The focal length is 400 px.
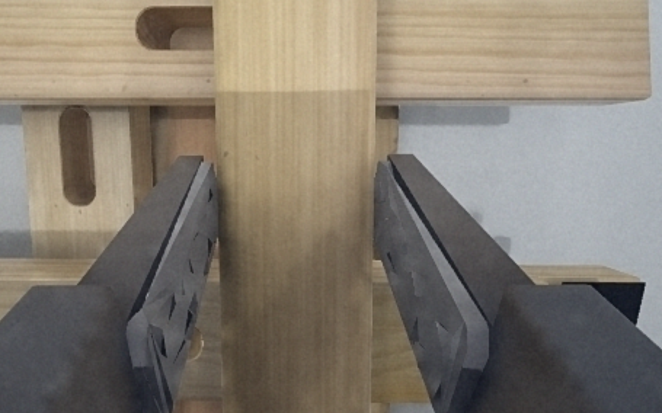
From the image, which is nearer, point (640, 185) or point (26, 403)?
point (26, 403)

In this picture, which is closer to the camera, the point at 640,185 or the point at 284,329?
the point at 284,329

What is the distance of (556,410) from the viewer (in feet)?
0.101

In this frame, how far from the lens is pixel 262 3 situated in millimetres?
62

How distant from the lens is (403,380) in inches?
4.39

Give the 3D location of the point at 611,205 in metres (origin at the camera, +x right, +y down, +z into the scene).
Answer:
(0.116, -0.002, 0.187)

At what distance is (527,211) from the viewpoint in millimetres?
184

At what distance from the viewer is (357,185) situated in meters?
0.070

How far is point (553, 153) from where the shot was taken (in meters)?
0.180

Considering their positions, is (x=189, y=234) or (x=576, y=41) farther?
(x=576, y=41)

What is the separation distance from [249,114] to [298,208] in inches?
0.72

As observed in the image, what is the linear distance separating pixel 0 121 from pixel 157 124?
81 millimetres

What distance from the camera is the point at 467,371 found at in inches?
1.61

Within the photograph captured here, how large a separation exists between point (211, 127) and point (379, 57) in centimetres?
6.7

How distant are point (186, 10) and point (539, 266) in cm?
12.0

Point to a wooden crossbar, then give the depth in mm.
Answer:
[300, 211], 69 mm

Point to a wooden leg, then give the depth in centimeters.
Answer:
(157,34), 9.7 centimeters

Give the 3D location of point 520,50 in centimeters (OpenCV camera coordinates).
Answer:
(4.4, -3.8, 10.0)

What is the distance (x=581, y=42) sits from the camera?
0.101 m
